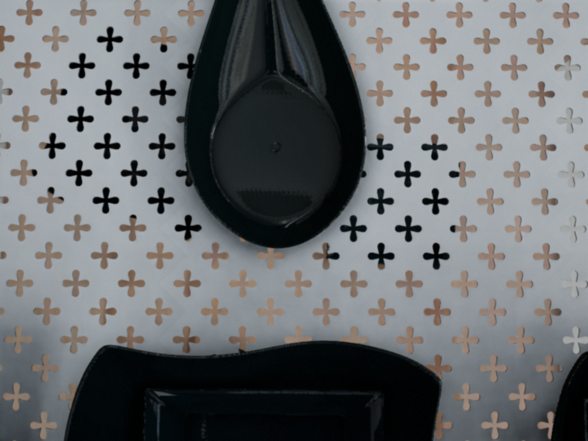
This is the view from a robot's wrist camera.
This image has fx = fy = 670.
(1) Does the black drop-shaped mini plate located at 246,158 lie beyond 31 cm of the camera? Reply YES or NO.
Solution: NO
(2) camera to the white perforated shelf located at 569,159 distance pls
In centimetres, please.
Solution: 19.7
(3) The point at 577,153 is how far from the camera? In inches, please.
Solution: 7.8
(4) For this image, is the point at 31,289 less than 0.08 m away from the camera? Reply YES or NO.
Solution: NO
